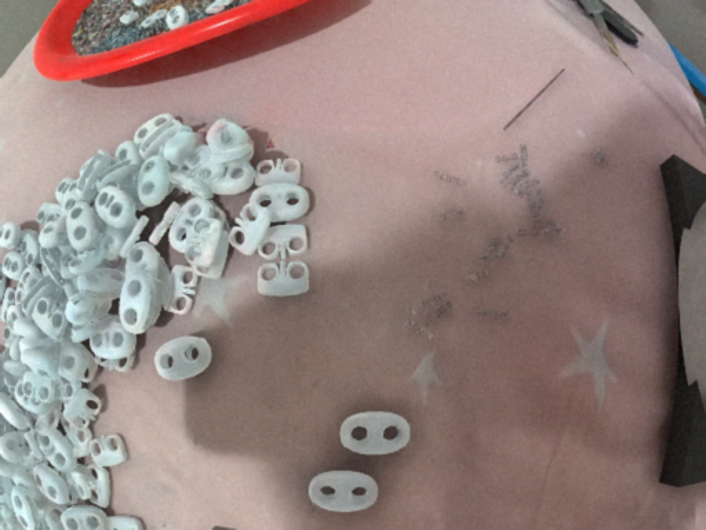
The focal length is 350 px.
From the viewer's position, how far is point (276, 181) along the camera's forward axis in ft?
0.414

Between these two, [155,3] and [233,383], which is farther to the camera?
[155,3]

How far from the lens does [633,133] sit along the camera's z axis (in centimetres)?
14.7

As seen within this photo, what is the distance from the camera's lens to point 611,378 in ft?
0.359

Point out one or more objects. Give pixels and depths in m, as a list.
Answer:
- white shell (345,501): 0.091 m

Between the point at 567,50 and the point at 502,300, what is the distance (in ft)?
0.594

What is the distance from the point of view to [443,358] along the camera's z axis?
11.2 centimetres

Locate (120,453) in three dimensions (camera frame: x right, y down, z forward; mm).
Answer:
(-87, 71, 95)

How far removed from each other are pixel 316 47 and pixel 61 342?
0.181m

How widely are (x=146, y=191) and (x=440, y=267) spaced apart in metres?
0.118

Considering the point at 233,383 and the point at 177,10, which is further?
the point at 177,10

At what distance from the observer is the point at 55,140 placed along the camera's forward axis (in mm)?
140

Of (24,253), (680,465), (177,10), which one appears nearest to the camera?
(680,465)

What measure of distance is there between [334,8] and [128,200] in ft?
0.518

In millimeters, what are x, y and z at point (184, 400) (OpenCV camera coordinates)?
(-60, 48, 106)

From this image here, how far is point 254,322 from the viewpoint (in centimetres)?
11.5

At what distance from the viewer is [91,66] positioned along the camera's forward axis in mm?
117

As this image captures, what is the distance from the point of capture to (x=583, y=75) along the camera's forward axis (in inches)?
6.20
